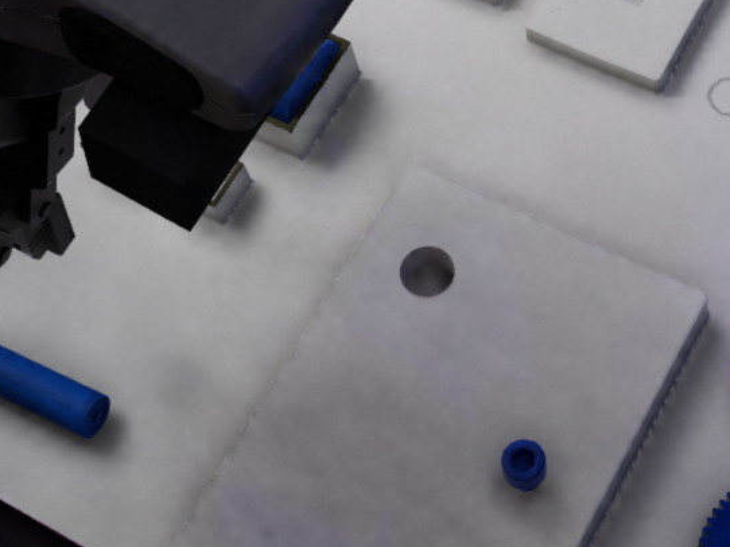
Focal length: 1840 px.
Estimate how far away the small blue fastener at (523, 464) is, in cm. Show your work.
Physical size ≈ 1.4 cm
Opposite edges: (523, 439), (523, 490)
Size in the image = 490 - 439 = 51 px
Depth = focal length * physical size / size in the image = 1840 * 1.4 / 51 = 50.5 cm
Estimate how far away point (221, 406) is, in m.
0.573
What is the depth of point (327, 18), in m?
0.368
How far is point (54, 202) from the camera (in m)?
0.511
